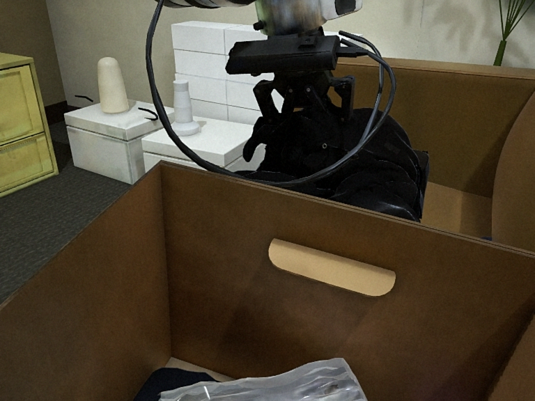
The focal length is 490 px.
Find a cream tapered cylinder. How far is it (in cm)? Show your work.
Pixel: (109, 103)
Edges: (107, 57), (115, 114)
Size in pixels = √((115 − 107)² + (114 − 57)²) = 58 px
Physical size ≈ 24.5 cm
Distance from the camera = focal length × physical size ÷ size in pixels = 490 × 24.5 ÷ 58 = 207.0 cm
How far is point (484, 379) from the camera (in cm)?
41.2
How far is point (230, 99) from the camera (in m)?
2.09
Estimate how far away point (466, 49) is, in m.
1.68
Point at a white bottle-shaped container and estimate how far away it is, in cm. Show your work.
Pixel: (183, 104)
Edges: (174, 80), (187, 135)
Size in pixels = √((187 − 174)² + (135 − 80)²) = 57 px
Physical size ≈ 21.5 cm
Distance from the camera = focal length × physical size ÷ size in pixels = 490 × 21.5 ÷ 57 = 184.8 cm
